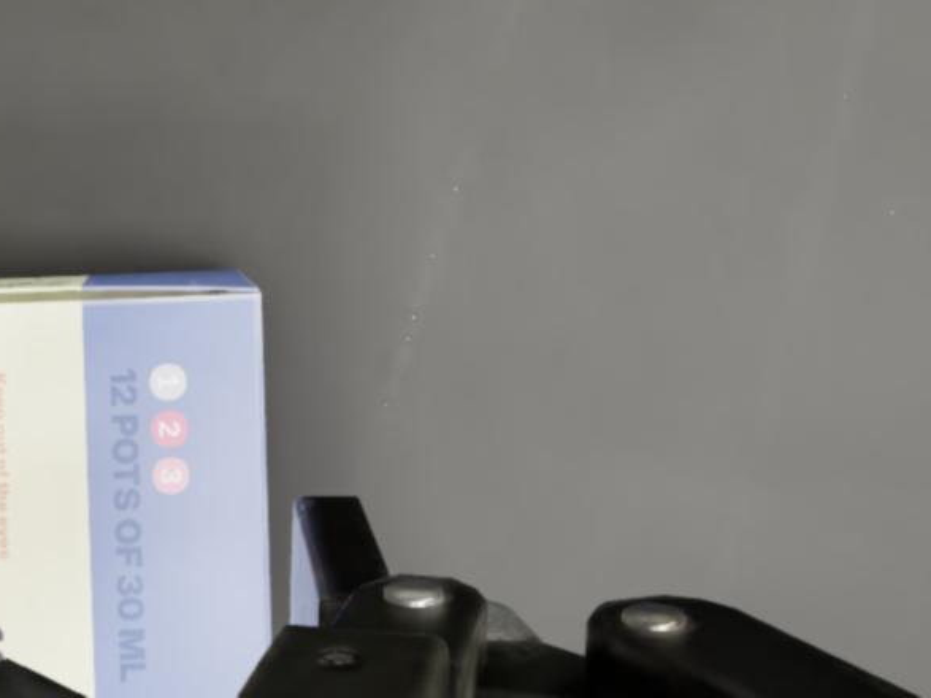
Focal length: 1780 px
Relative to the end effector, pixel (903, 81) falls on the right.
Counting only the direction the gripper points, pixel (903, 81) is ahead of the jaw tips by four inches.
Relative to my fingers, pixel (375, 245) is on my right.
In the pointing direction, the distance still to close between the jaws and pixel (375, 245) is four inches.
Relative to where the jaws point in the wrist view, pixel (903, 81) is two inches up.
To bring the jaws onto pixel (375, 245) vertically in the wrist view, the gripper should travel one inch up.
